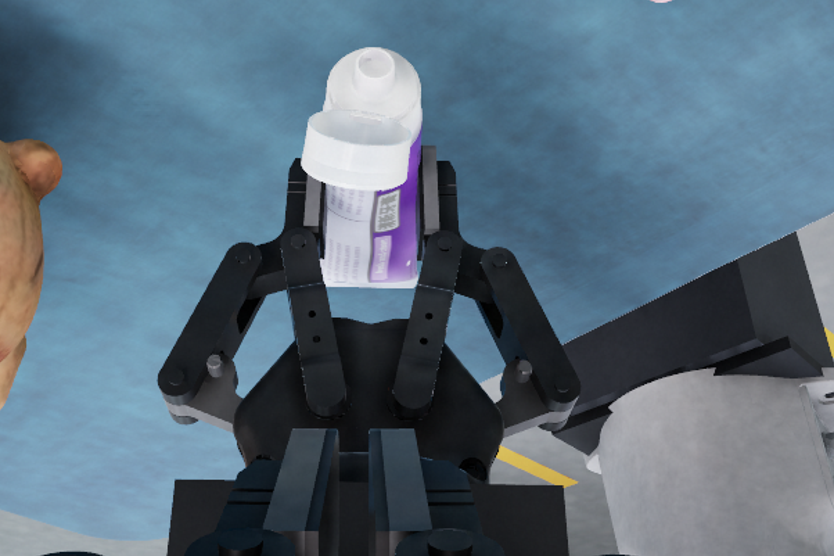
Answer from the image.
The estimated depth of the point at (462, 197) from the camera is 51 centimetres.
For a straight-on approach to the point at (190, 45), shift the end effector 7 centimetres to the left and 7 centimetres up.
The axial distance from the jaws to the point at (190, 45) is 30 centimetres.
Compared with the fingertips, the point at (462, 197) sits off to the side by 5 centimetres to the right.
